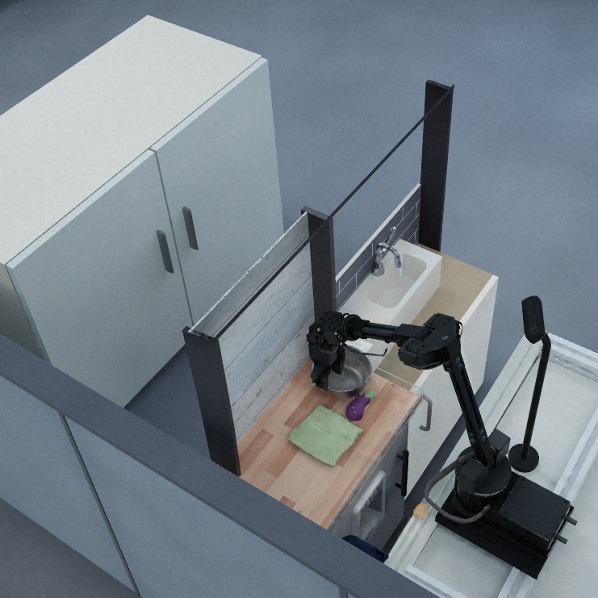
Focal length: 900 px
Q1. what depth is the surface at (493, 229) at
[metres] Leave out the unit.
A1. 2.9

Q2. Need depth of the surface at (363, 367) from the camera. [metres] Leave out the unit.
A2. 1.8

Q3. What depth would a depth sensor at the camera report for the green cloth seen at (324, 442), in metres? Leave out the unit.
A3. 1.7

Q4. How long would a straight line from the green cloth seen at (324, 442) to the surface at (597, 119) be, in metres? Leave out the unit.
A4. 2.0

